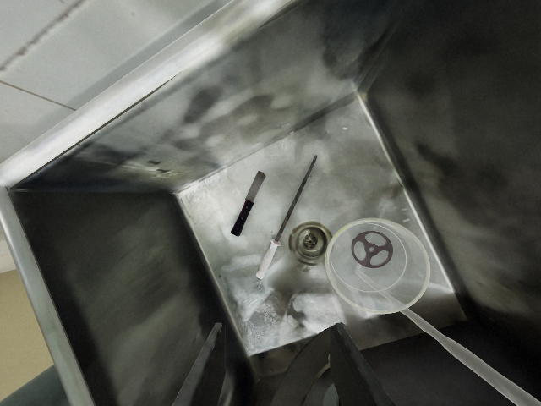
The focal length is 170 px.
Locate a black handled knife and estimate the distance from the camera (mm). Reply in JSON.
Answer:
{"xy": [248, 208], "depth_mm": 494}

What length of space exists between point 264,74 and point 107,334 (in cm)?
45.6

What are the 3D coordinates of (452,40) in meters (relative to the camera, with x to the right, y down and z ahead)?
(0.234, -0.209, 0.221)

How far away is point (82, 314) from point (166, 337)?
155 millimetres

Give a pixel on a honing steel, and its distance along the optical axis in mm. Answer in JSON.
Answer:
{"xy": [265, 264], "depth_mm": 487}

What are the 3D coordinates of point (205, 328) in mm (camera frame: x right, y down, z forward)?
(-163, 316, 434)

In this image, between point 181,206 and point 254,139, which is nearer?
point 254,139

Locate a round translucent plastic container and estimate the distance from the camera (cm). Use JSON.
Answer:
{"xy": [395, 279], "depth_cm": 44.9}

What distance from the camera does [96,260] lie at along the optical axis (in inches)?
11.50

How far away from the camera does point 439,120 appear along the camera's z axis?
280mm

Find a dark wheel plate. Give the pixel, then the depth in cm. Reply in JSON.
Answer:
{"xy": [363, 261], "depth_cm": 45.4}

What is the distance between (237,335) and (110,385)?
336 millimetres

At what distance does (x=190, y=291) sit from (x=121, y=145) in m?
0.362

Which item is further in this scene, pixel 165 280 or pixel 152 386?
pixel 165 280

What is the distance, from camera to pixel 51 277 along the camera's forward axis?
238mm

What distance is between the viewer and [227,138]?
0.370 meters

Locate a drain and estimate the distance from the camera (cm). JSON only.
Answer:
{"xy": [311, 247], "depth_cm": 52.7}

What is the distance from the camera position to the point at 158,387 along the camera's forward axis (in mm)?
296

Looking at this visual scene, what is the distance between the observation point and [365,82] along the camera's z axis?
40.1 cm

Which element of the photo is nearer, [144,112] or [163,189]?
[144,112]

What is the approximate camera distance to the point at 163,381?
0.306 m

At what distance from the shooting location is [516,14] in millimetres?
168
